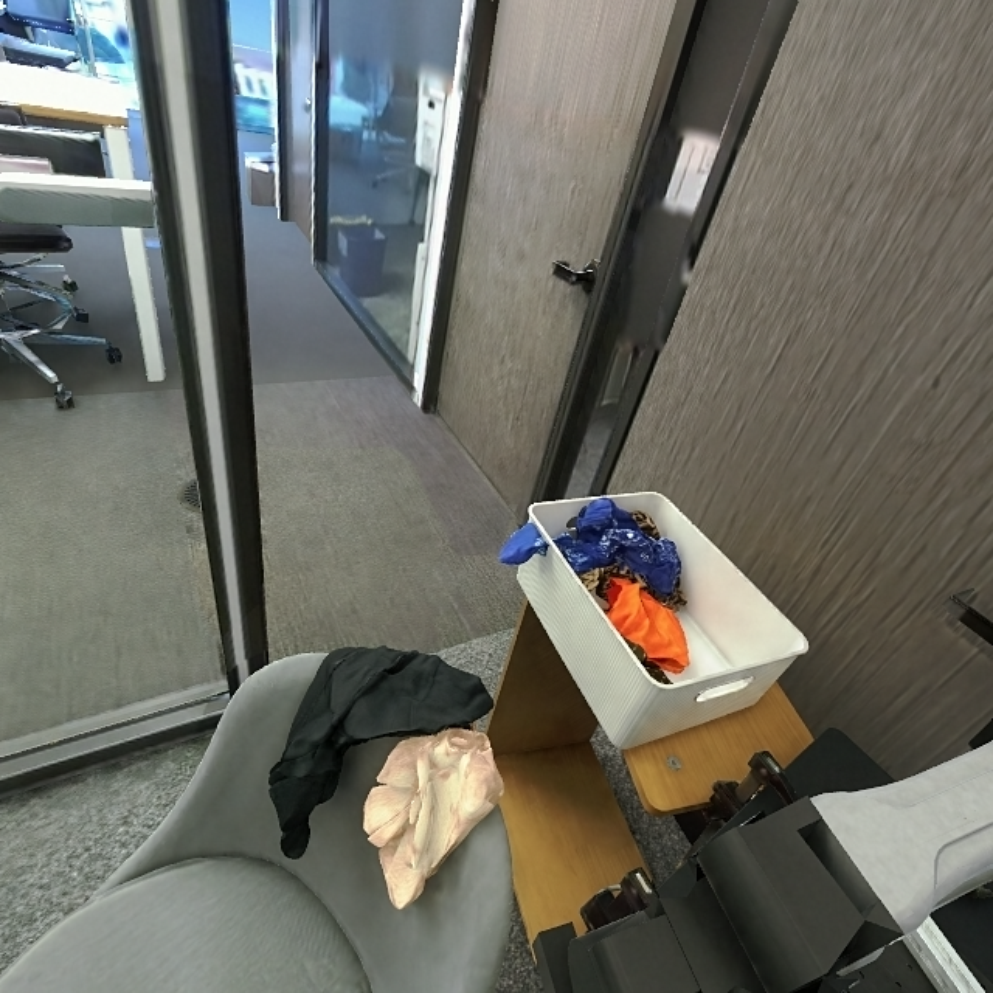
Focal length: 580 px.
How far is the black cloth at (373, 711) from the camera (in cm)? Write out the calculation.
Actual size ≈ 24.7 cm
Edges: (268, 790), (442, 660)
Size in the image = √((442 - 268)² + (790 - 660)²) = 217 px
Depth = focal length · actual size / size in the image = 580 · 24.7 / 217 = 66.0 cm
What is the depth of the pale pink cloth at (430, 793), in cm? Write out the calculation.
Actual size ≈ 17.8 cm
Edges: (379, 854), (482, 732)
Size in the image = √((482 - 379)² + (854 - 732)²) = 160 px
Depth = focal length · actual size / size in the image = 580 · 17.8 / 160 = 64.5 cm
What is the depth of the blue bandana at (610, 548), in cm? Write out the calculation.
Actual size ≈ 20.7 cm
Edges: (575, 524), (673, 591)
Size in the image = √((673 - 575)² + (591 - 524)²) = 119 px
Depth = focal length · actual size / size in the image = 580 · 20.7 / 119 = 100.9 cm
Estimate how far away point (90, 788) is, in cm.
125.8
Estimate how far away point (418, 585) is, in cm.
189.4
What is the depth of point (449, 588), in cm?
190.8
